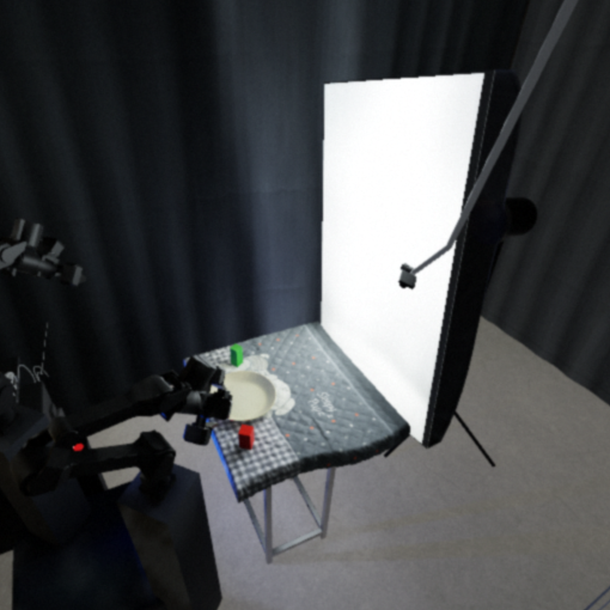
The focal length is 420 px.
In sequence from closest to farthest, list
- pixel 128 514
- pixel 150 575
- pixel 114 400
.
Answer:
pixel 114 400, pixel 128 514, pixel 150 575

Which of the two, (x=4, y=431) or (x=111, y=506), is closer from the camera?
(x=4, y=431)

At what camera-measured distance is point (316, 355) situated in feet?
4.572

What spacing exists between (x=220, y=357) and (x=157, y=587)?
2.297 ft

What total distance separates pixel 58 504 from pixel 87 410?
2.491 feet

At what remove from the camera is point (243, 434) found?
1.046 meters

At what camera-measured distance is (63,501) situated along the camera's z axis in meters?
1.273

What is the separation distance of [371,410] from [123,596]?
942 mm

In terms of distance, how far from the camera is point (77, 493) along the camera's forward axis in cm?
132.5

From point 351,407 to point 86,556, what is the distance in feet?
3.266

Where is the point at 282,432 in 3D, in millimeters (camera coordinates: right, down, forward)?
(-62, 352, 1128)

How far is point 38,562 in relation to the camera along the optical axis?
126.7 centimetres

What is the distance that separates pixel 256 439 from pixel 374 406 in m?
0.357

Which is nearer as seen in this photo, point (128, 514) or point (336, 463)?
point (128, 514)

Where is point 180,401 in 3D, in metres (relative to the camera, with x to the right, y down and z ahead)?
(-0.258, 0.204, 0.847)

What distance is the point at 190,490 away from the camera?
3.229 feet

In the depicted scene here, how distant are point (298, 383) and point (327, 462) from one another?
0.892 ft

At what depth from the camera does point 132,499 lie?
944mm

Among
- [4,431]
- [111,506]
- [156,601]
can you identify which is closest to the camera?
[4,431]

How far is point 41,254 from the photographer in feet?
3.591

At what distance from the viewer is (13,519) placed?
56.32 inches

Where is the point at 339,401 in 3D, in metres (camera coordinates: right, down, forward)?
(0.096, 0.289, 1.232)

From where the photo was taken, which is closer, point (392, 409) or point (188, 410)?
point (188, 410)
